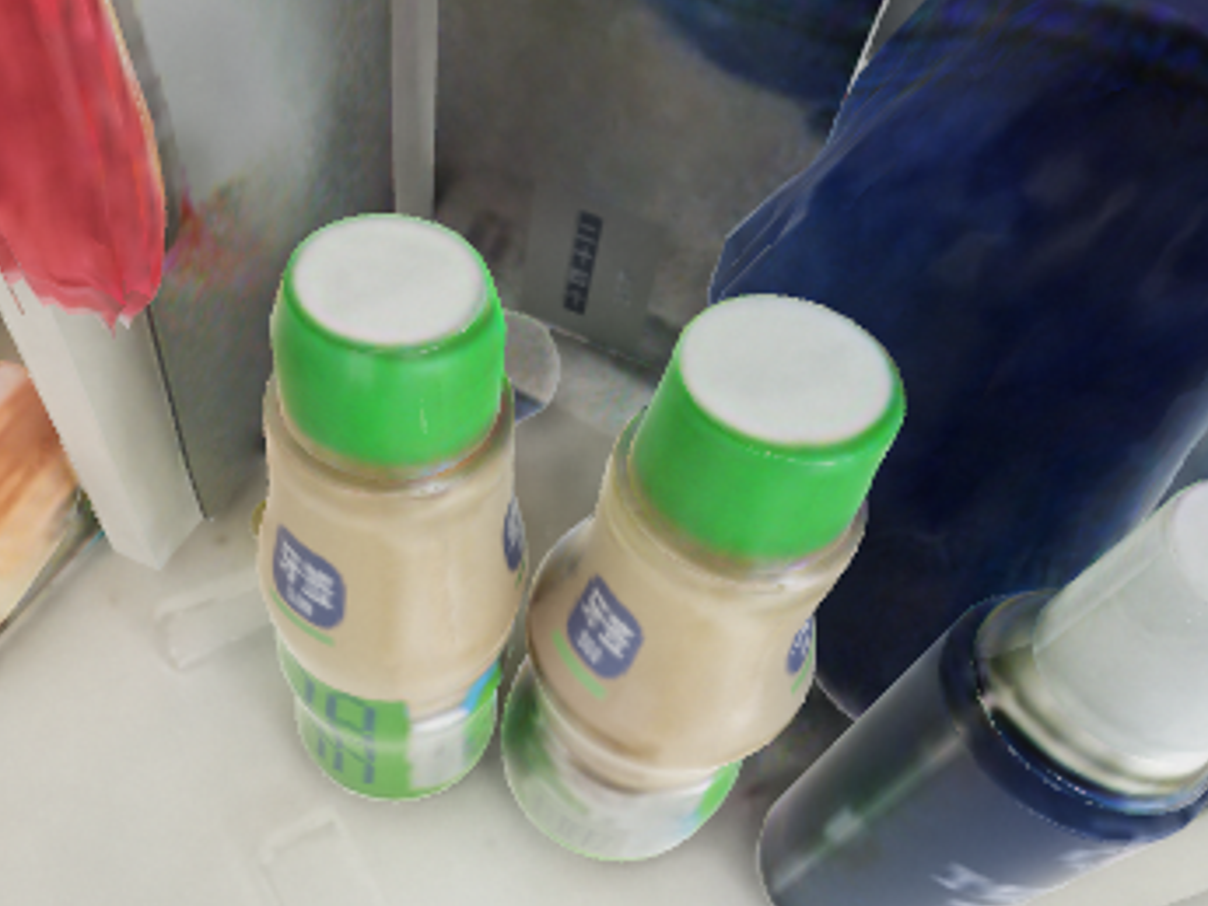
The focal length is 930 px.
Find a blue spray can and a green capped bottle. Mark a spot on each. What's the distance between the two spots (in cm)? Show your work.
Blue spray can: pixel (926, 851), depth ≈ 19.6 cm
Green capped bottle: pixel (691, 683), depth ≈ 18.3 cm
Difference across the image ≈ 6.3 cm
Depth difference = 19.6 - 18.3 = 1.3 cm
Total distance = sqrt(difference across the image^2 + depth difference^2) = sqrt(6.3^2 + 1.3^2) = 6.4 cm
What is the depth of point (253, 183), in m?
0.254
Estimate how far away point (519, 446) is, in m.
0.351
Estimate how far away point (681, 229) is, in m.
0.324
